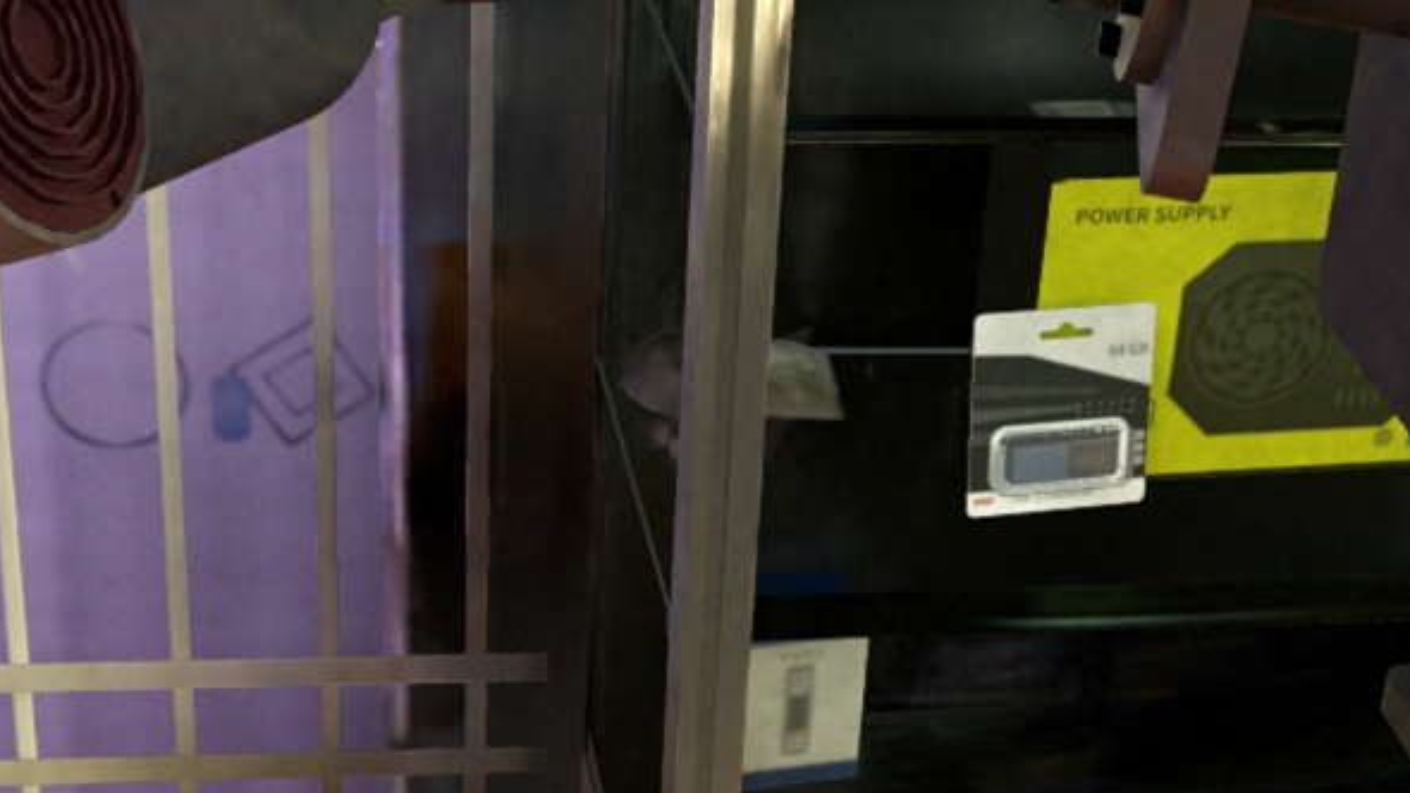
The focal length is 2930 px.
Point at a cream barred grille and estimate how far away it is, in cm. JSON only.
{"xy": [142, 674], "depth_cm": 179.9}
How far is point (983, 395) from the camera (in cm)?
150.9
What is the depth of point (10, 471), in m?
1.734
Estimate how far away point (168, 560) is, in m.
1.775
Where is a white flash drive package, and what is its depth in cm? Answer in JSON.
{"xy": [1095, 426], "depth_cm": 153.0}
